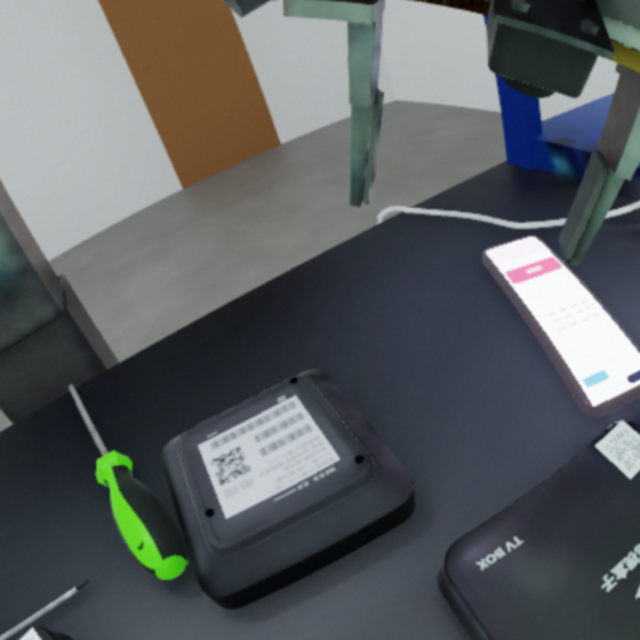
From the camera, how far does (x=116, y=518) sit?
20.9 cm

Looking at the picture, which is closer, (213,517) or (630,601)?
(630,601)

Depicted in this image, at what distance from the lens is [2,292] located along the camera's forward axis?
1.464 feet

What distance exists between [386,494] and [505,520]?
0.185ft

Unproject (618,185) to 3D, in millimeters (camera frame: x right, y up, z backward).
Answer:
(107, 48, -137)

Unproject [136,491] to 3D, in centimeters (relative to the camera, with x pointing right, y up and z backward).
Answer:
(-9.6, -9.2, -22.1)

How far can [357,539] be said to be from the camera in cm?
19.2

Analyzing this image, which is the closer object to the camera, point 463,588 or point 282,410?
point 463,588

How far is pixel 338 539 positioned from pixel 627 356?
197 mm

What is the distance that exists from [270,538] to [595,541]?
13.4 centimetres

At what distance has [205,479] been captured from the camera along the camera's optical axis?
0.691 ft

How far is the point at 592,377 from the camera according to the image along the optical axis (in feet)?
0.760

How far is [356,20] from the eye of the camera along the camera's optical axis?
11.6 centimetres

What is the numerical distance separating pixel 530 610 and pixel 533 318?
193mm

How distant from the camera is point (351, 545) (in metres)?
0.192

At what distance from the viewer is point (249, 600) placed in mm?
181

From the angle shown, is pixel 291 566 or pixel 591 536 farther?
pixel 291 566
